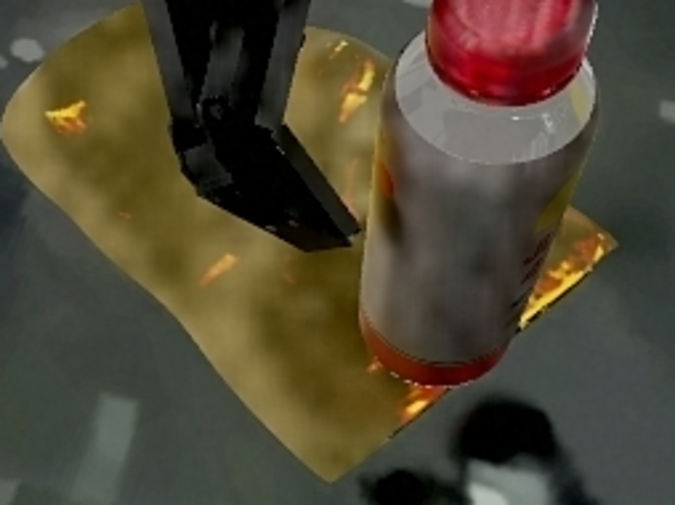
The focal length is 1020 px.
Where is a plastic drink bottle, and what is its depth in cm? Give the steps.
Location: (437, 285)
Edges: (369, 198), (554, 232)
Span in the image = sqrt((554 - 369)^2 + (232 - 198)^2) = 188 px
Physical span: about 5.8 cm
Depth = focal length * physical span / span in the image = 1020 * 5.8 / 188 = 31.5 cm
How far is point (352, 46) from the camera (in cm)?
46.6
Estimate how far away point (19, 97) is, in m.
0.49
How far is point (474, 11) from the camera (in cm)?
25.7
